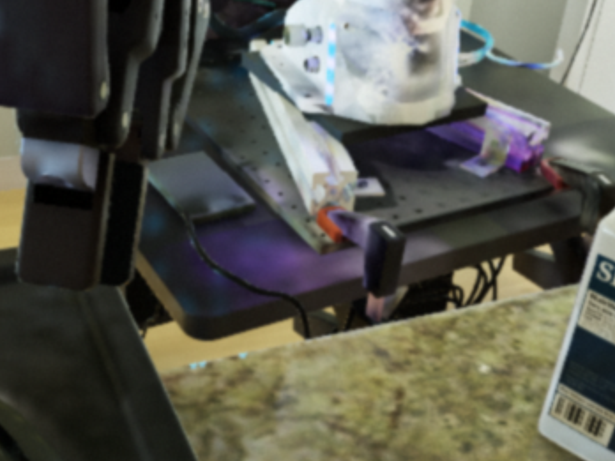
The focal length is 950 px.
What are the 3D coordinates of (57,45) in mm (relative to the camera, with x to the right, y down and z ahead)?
(-57, -42, 215)

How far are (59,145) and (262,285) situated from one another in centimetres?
53.6

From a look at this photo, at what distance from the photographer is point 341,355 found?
1.726ft

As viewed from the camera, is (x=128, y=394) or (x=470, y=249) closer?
(x=128, y=394)

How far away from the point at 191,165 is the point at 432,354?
0.435 m

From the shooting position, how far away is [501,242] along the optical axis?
2.827 feet

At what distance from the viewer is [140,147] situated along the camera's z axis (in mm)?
285

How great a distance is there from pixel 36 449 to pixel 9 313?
0.320 feet

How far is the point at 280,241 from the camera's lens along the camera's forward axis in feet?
2.701

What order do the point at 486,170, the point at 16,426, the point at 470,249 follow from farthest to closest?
the point at 486,170
the point at 470,249
the point at 16,426

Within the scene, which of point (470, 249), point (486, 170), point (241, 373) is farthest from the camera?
point (486, 170)

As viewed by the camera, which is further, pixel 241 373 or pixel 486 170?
pixel 486 170

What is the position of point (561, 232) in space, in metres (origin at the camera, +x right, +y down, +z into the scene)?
(0.237, 0.002, 0.900)

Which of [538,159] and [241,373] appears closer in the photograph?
[241,373]

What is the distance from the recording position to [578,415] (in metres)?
0.461

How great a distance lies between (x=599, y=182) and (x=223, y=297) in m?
0.361

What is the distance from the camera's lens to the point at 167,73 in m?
0.279

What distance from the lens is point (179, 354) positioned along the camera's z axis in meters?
1.921

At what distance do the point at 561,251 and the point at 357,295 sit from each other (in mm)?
253

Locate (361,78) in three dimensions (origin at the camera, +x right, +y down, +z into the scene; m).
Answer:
(0.049, -0.138, 0.875)

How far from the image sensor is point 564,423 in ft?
1.536

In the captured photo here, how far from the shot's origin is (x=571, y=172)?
0.906m

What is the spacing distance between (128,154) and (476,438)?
27.2cm
